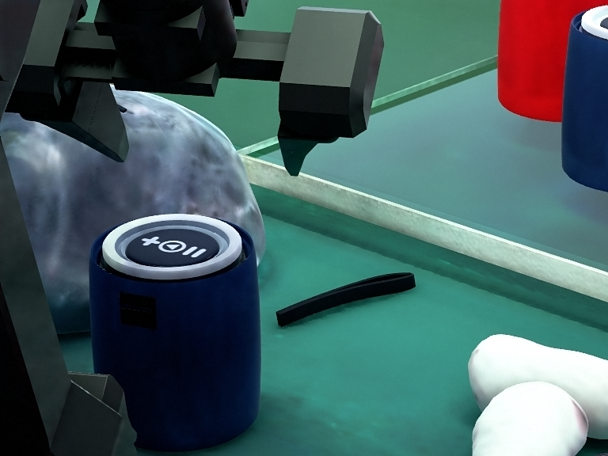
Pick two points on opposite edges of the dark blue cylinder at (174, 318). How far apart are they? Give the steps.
Actual span ≈ 12.4 cm
Edge pixels: (170, 214), (181, 452)
Span in the image = sqrt((181 - 170)^2 + (452 - 214)^2) = 238 px
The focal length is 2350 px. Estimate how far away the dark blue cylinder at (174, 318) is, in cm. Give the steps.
Distance = focal length * actual span / span in the image = 2350 * 12.4 / 238 = 122.4 cm
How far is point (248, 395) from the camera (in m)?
1.210
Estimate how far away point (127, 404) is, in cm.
119.5
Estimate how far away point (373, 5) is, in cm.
188.6
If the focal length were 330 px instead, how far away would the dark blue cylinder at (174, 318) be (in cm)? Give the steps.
Distance = focal length * actual span / span in the image = 330 * 12.4 / 238 = 17.2 cm
